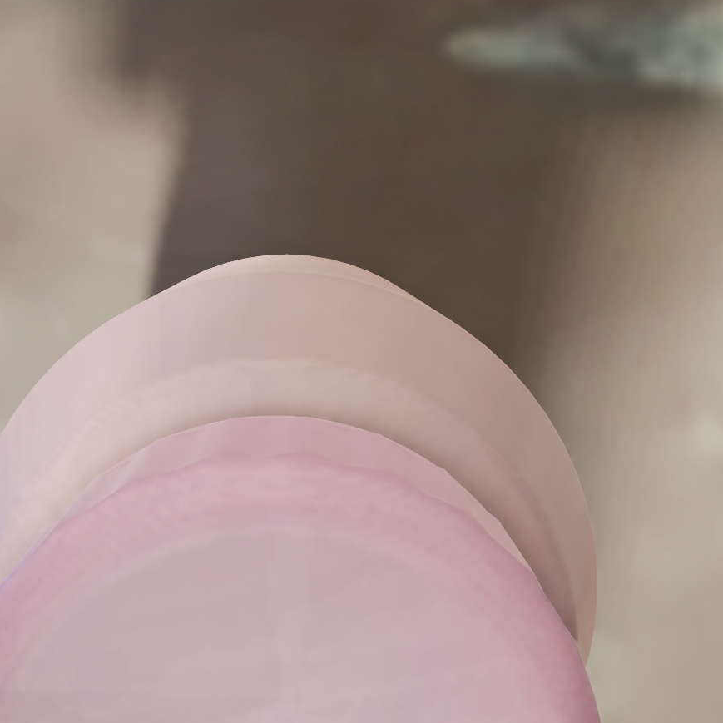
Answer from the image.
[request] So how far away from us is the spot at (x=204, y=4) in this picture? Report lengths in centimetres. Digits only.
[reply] 29.6
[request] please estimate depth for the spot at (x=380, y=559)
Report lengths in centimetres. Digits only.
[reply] 9.9
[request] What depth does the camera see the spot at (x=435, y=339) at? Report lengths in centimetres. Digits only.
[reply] 14.7
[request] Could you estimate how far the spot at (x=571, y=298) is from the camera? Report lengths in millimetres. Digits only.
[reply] 308
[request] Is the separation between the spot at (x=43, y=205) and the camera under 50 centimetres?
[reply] yes
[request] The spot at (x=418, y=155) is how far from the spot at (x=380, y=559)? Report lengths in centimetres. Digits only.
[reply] 21.3
